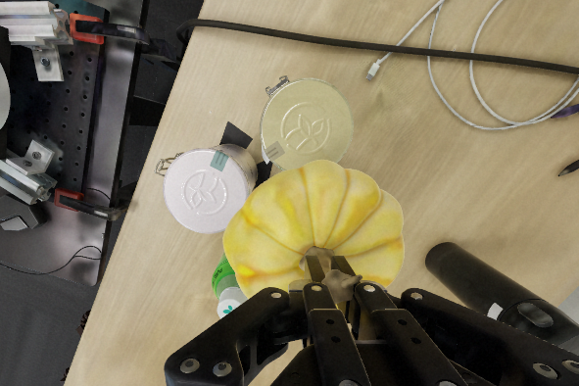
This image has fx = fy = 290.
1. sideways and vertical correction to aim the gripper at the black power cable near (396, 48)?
Right: 5.5 inches and up: 7.2 inches.
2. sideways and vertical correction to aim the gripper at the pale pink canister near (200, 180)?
Left: 4.1 inches and up: 1.1 inches.
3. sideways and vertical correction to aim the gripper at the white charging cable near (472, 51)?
Right: 9.7 inches and up: 7.1 inches.
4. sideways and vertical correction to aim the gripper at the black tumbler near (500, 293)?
Right: 9.5 inches and down: 4.1 inches.
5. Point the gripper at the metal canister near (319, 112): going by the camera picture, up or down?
Up.
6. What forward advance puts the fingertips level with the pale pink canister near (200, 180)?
About 5.7 inches.
